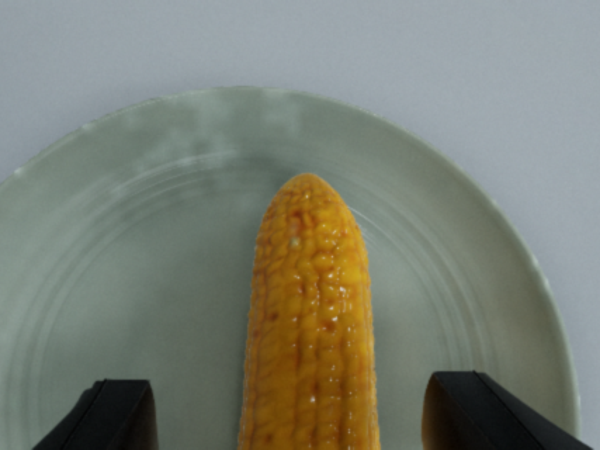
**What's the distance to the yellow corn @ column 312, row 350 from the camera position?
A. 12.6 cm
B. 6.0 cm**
A

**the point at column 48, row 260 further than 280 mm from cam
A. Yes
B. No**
B

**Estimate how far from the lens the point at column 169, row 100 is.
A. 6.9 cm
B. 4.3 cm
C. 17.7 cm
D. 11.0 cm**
C

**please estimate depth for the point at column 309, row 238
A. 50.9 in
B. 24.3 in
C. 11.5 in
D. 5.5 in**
D

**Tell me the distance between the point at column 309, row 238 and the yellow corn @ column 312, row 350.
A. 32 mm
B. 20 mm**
A

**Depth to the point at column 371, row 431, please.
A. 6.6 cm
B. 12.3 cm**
B

